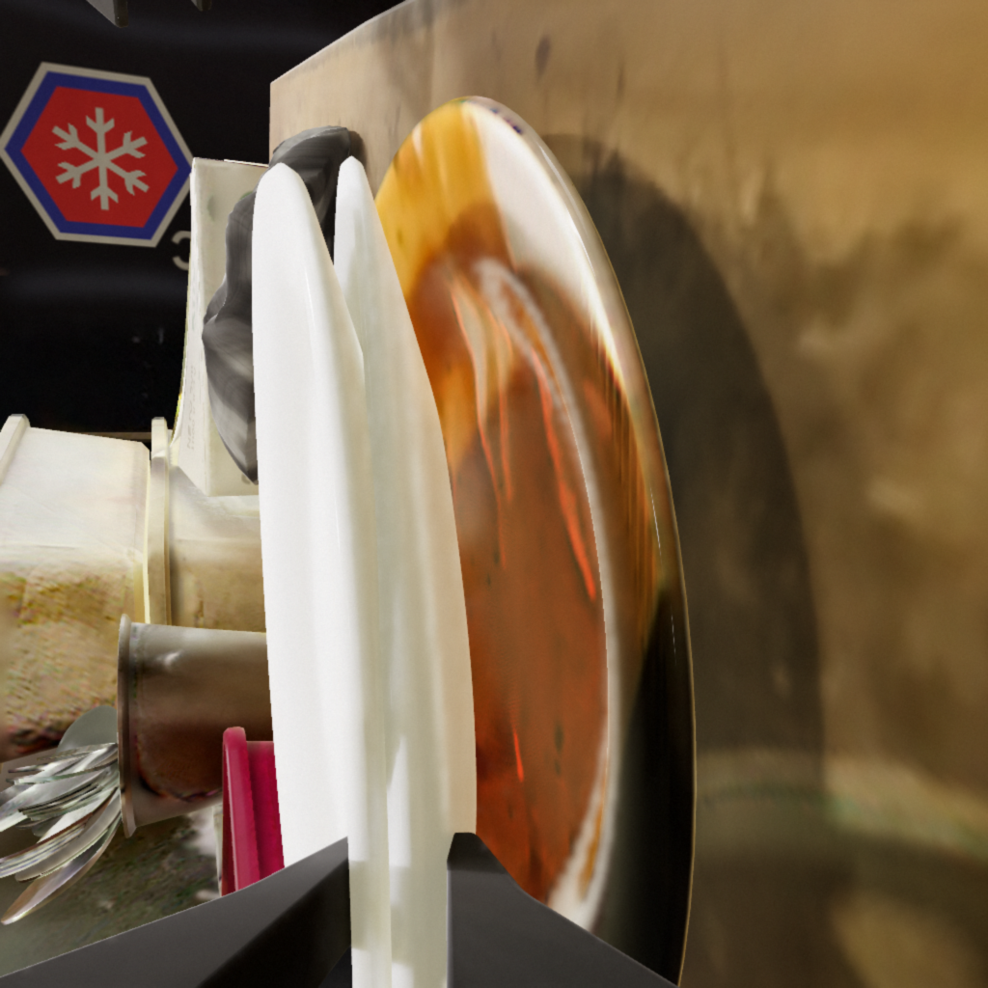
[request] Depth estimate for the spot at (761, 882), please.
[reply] Approx. 136 mm
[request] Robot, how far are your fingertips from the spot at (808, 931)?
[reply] Approx. 64 mm
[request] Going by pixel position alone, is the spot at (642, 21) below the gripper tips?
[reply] No
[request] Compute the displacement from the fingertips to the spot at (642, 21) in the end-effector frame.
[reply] 40 mm right, then 139 mm up, then 73 mm forward
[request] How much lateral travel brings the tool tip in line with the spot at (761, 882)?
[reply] 56 mm right
